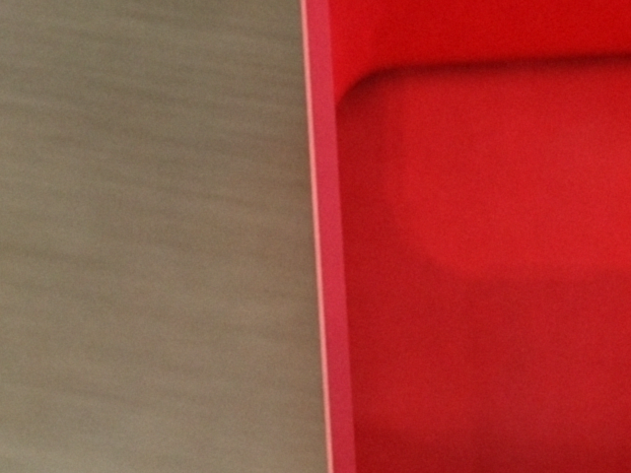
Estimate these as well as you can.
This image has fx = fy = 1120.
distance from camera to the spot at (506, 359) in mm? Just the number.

211

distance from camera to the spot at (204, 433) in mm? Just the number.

212

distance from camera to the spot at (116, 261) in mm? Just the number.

213

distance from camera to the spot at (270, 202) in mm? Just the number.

214

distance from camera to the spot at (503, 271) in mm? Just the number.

211

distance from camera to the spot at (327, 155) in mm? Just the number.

97

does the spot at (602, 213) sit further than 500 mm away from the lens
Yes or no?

no

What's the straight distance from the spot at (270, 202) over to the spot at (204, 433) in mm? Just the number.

46

